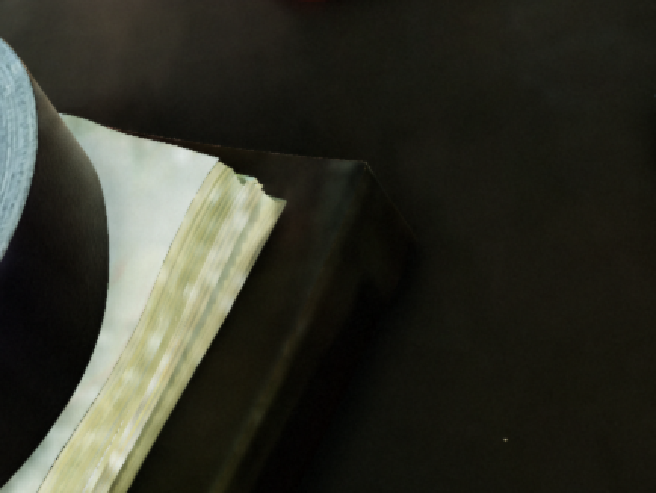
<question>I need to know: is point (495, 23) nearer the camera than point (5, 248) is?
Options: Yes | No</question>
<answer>No</answer>
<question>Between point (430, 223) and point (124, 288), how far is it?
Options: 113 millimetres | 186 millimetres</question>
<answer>113 millimetres</answer>
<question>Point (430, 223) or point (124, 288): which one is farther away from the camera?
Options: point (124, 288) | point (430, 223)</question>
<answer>point (430, 223)</answer>
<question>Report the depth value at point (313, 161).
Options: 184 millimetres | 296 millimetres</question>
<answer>296 millimetres</answer>
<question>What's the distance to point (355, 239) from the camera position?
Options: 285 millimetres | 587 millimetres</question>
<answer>285 millimetres</answer>
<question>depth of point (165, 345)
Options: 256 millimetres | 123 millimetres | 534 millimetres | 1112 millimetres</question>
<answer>256 millimetres</answer>
